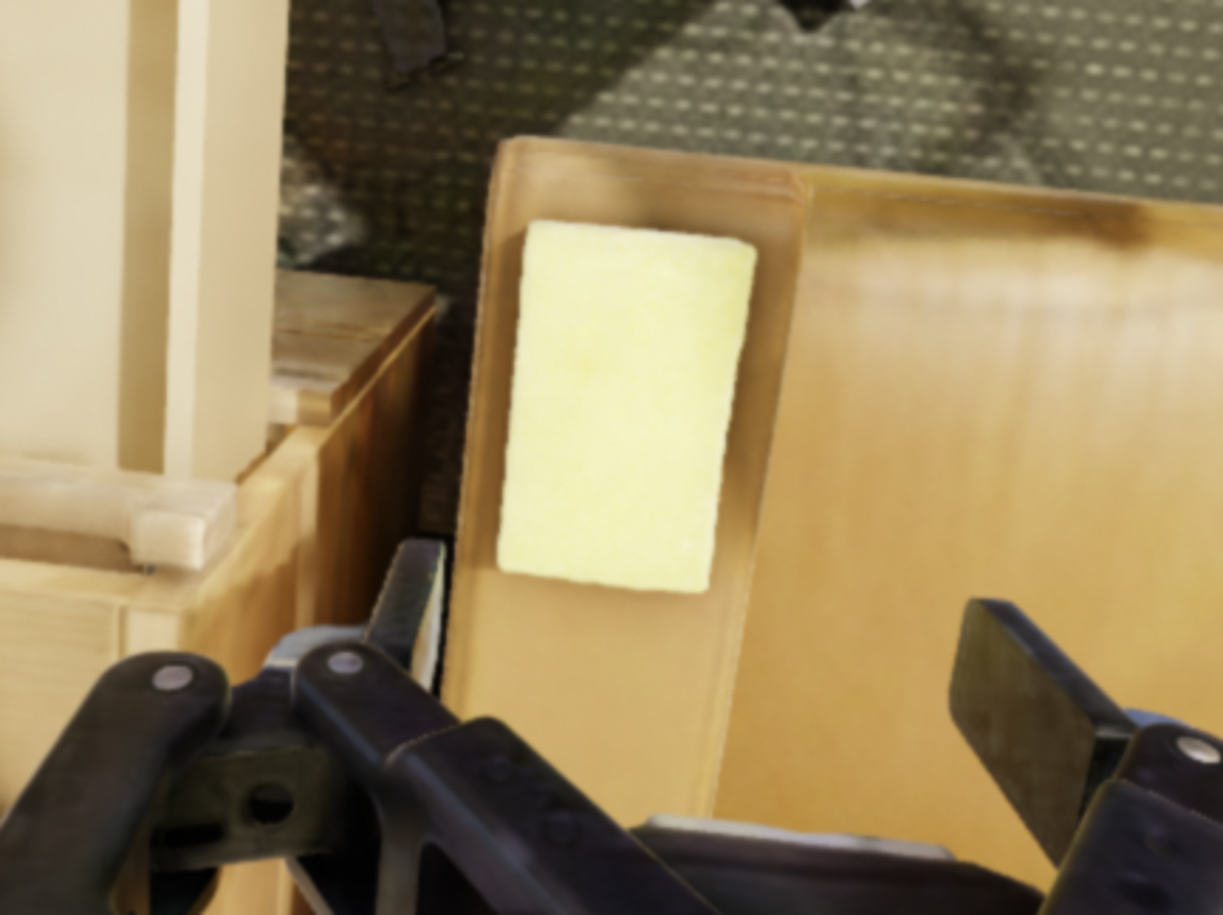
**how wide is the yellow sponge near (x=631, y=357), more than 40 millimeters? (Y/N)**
Y

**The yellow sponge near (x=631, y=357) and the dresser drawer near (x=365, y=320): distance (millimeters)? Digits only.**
437

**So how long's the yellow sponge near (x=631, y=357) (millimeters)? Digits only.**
114

